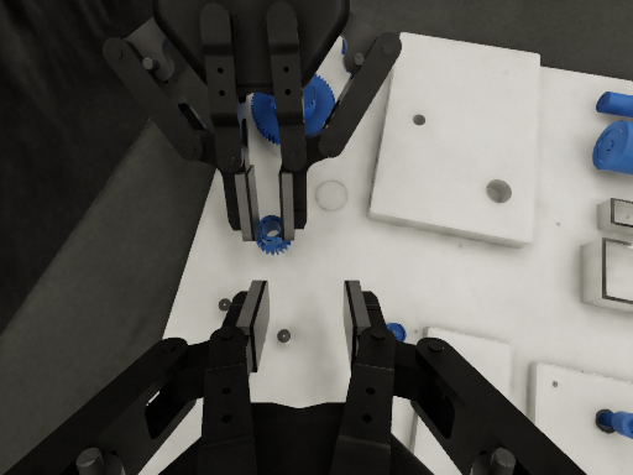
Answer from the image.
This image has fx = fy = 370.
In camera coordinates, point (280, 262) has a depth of 246 mm.
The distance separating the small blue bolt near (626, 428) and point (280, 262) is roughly 210 mm.
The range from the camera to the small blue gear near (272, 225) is 221 mm.
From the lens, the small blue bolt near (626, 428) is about 192 mm away.
